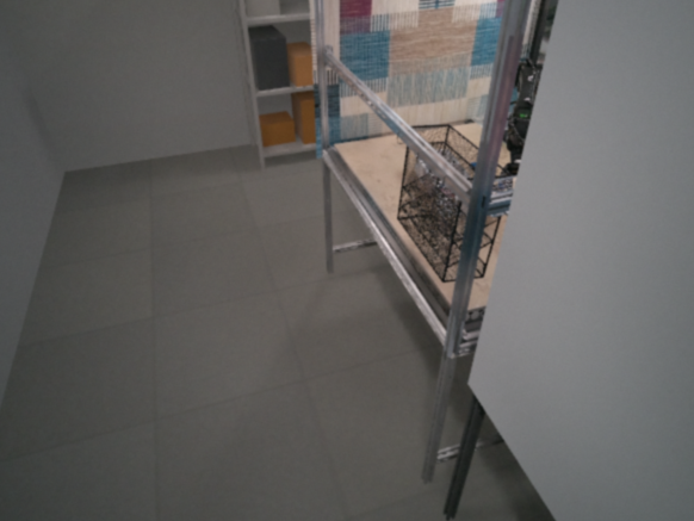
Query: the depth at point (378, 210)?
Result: 1.75 m
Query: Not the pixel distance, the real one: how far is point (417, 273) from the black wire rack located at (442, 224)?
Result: 0.27 m
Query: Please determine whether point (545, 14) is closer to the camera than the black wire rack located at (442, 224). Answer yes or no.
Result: no
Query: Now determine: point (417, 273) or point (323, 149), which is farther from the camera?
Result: point (323, 149)
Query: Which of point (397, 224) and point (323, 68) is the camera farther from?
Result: point (323, 68)
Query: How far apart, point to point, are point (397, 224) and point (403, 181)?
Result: 0.23 m
